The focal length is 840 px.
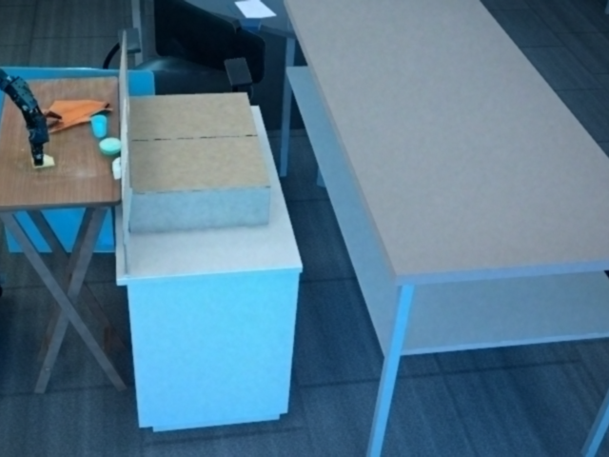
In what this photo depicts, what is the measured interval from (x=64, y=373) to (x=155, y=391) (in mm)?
457

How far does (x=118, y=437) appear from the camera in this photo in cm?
253.4

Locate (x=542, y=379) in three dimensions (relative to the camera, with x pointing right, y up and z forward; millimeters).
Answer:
(802, -508, 2840)

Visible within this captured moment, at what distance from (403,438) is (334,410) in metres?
0.23

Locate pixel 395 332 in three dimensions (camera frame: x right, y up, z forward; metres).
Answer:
(0.223, -0.256, 2.070)

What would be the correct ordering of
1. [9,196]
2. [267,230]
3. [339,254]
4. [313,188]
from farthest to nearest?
[313,188] → [339,254] → [267,230] → [9,196]

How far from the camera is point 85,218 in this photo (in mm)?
2411

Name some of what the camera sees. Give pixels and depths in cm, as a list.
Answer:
- long thin upright panel [127, 194]: 200.5 cm

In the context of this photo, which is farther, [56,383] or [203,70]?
[203,70]

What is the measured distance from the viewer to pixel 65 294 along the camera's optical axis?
7.812ft

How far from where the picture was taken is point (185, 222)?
2269mm

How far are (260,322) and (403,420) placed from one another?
0.66 metres

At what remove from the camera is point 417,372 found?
2823 millimetres

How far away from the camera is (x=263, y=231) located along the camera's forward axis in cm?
230.6

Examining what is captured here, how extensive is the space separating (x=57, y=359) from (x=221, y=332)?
0.75m

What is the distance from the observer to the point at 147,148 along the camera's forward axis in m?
2.34

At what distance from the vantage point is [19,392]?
264.0cm

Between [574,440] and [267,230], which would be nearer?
[267,230]
